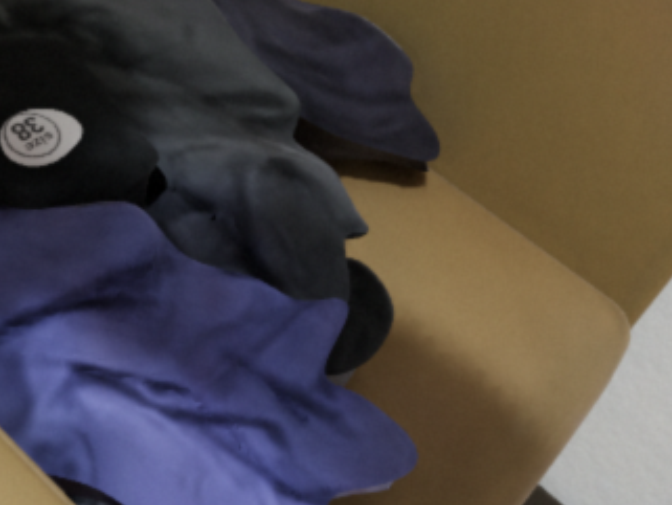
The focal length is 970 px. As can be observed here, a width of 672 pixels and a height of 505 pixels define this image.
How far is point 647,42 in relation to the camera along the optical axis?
2.372 feet

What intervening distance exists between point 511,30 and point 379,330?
34.5 cm

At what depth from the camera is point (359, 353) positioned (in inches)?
21.21

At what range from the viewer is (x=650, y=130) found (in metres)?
0.750

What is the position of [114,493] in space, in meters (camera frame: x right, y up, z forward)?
(-0.090, -0.097, 0.392)

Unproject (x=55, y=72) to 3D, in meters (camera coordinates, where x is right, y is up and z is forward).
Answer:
(-0.144, 0.093, 0.499)

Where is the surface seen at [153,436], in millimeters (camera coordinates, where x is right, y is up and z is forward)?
(-76, -77, 406)

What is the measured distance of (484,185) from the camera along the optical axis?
0.865 meters

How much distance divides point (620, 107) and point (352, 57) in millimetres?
214

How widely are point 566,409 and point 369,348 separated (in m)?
0.231

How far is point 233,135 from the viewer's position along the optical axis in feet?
1.954

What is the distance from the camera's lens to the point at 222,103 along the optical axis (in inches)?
24.58

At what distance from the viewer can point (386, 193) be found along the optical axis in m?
0.816

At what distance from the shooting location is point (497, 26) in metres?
0.792

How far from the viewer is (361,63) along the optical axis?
767 mm

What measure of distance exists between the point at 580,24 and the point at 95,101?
16.32 inches
